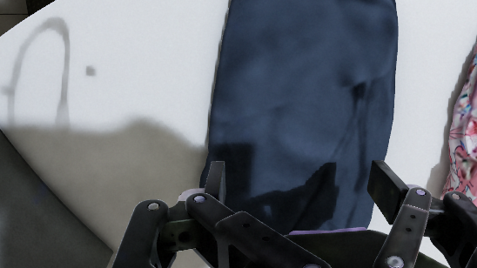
> Distance-wise, which is closer to the fingertips: the point at (15, 119) or the point at (262, 71)?
That's the point at (262, 71).
